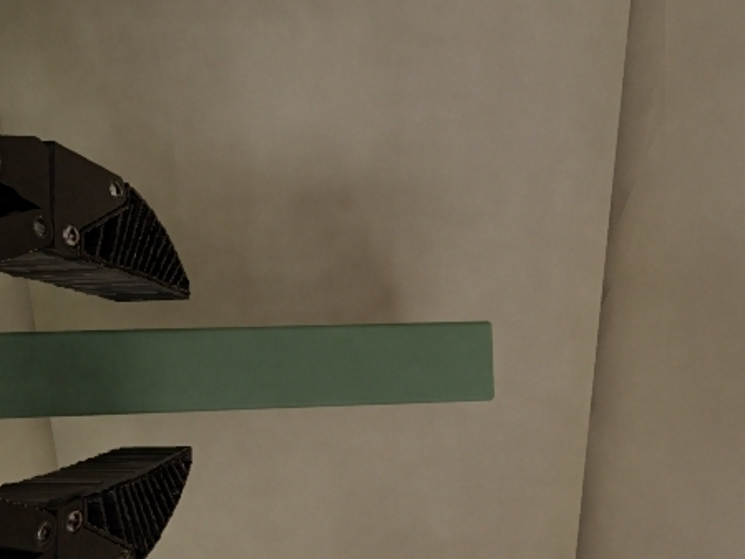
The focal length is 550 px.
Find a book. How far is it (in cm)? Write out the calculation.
Position in the image: (435, 364)
Opposite edges: (202, 327), (204, 411)
Size in the image = sqrt((204 - 202)**2 + (411 - 327)**2) = 84 px
Physical size ~ 2.6 cm
Depth = focal length * physical size / size in the image = 550 * 2.6 / 84 = 17.0 cm
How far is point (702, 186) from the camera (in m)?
0.258
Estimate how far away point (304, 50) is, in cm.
30.3
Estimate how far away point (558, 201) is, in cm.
33.7
